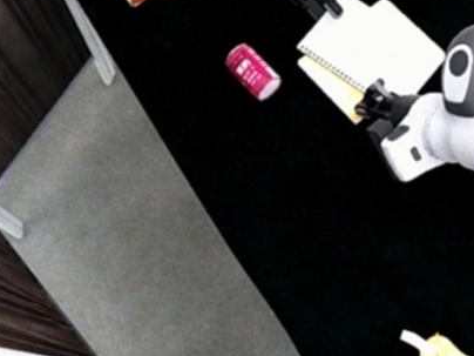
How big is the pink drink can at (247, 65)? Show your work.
Physical span ≈ 9.8 cm
Edges: (233, 50), (273, 93)
Apparent span = √((273 − 233)² + (93 − 50)²) = 59 px
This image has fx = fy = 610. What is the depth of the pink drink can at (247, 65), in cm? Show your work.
Depth = focal length × physical span / apparent span = 610 × 9.8 / 59 = 101.3 cm
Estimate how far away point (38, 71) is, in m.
1.47
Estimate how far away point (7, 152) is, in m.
1.49
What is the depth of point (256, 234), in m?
0.93
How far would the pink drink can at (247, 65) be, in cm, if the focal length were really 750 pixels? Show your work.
Depth = focal length × physical span / apparent span = 750 × 9.8 / 59 = 124.6 cm
